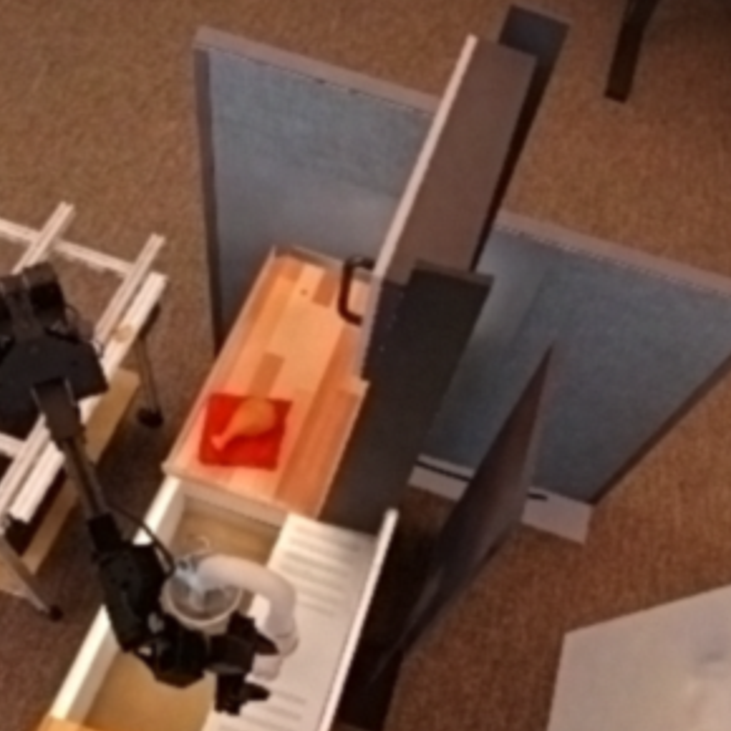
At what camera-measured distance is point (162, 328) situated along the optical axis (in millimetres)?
1770

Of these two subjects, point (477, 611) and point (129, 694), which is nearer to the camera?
point (129, 694)

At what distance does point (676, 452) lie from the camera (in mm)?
1767

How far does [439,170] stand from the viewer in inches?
26.87

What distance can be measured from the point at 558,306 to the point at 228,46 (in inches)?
22.77

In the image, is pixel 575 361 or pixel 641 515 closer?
pixel 575 361

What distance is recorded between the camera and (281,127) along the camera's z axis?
106.1 cm

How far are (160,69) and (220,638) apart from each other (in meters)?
1.854

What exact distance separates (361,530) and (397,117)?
0.519 m

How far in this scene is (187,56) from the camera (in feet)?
7.386

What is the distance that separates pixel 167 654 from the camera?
2.305 feet

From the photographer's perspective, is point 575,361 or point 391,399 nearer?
point 391,399

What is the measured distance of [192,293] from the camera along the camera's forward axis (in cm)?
183.2

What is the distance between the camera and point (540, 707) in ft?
4.672

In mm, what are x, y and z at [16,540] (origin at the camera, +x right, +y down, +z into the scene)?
(-546, 279, 1245)

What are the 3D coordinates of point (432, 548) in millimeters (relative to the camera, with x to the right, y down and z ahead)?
(140, 373, 1570)

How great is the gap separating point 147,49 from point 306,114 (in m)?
1.419
